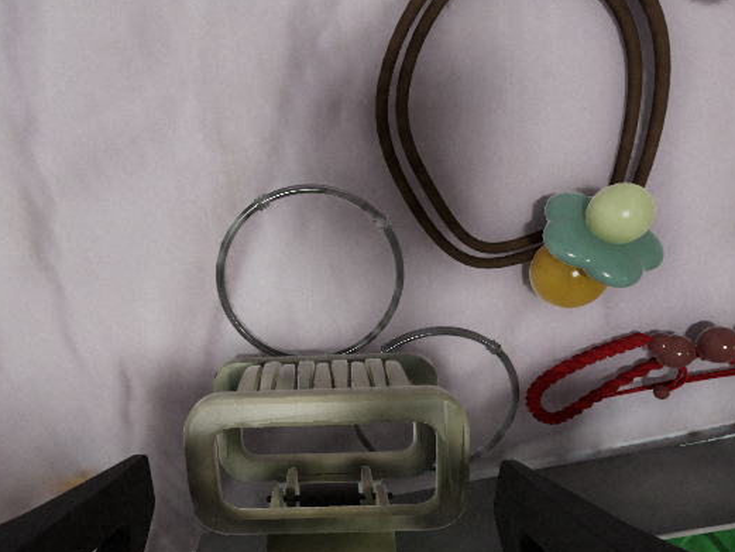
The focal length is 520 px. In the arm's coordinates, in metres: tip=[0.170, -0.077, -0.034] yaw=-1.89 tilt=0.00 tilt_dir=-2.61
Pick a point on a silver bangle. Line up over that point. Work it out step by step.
Silver bangle: at (380, 222)
Where the gripper would land: (322, 400)
Gap right in the image ≈ 0.013 m
Gap up in the image ≈ 0.050 m
Image right, in the arm's axes = (cos(yaw), sin(yaw)) = (cos(-1.89), sin(-1.89)) = (-0.314, -0.949)
Image up, in the arm's axes = (-sin(yaw), cos(yaw)) = (0.949, -0.314)
Move = gap right * image right + gap up * image up = 0.013 * (-0.314, -0.949) + 0.050 * (0.949, -0.314) = (0.043, -0.028) m
Goal = tip + move = (0.170, -0.077) + (0.043, -0.028) = (0.213, -0.105) m
Length of the move = sqrt(0.043^2 + (-0.028)^2) = 0.051 m
Lined up before the move (within 0.02 m)? 0.051 >= 0.02, so no
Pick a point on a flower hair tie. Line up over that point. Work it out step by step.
Flower hair tie: at (617, 259)
Where the gripper would land: (322, 400)
Gap right in the image ≈ 0.057 m
Gap up in the image ≈ 0.046 m
Image right, in the arm's axes = (cos(yaw), sin(yaw)) = (cos(-1.89), sin(-1.89)) = (-0.314, -0.949)
Image up, in the arm's axes = (-sin(yaw), cos(yaw)) = (0.949, -0.314)
Move = gap right * image right + gap up * image up = 0.057 * (-0.314, -0.949) + 0.046 * (0.949, -0.314) = (0.026, -0.069) m
Goal = tip + move = (0.170, -0.077) + (0.026, -0.069) = (0.196, -0.146) m
Length of the move = sqrt(0.026^2 + (-0.069)^2) = 0.074 m
Lined up before the move (within 0.02 m)? 0.074 >= 0.02, so no
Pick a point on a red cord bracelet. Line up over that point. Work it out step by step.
Red cord bracelet: at (666, 350)
Where the gripper would land: (322, 400)
Gap right in the image ≈ 0.085 m
Gap up in the image ≈ 0.017 m
Image right, in the arm's axes = (cos(yaw), sin(yaw)) = (cos(-1.89), sin(-1.89)) = (-0.314, -0.949)
Image up, in the arm's axes = (-sin(yaw), cos(yaw)) = (0.949, -0.314)
Move = gap right * image right + gap up * image up = 0.085 * (-0.314, -0.949) + 0.017 * (0.949, -0.314) = (-0.011, -0.086) m
Goal = tip + move = (0.170, -0.077) + (-0.011, -0.086) = (0.159, -0.163) m
Length of the move = sqrt((-0.011)^2 + (-0.086)^2) = 0.087 m
Lined up before the move (within 0.02 m)? 0.087 >= 0.02, so no
